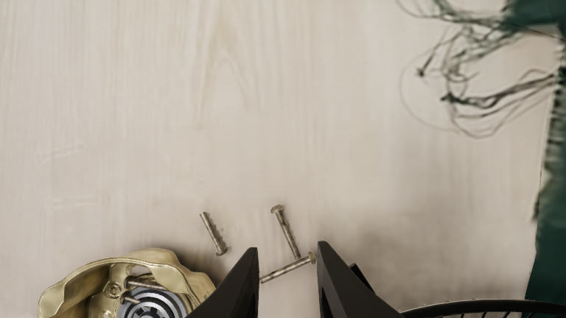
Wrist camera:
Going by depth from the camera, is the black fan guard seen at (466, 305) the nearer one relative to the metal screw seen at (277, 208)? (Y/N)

Y

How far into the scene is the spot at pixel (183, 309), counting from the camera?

about 7.2 in

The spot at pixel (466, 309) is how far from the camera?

about 5.4 in

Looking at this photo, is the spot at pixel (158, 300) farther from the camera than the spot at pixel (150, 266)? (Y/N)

Y

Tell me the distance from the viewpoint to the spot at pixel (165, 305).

about 7.1 in

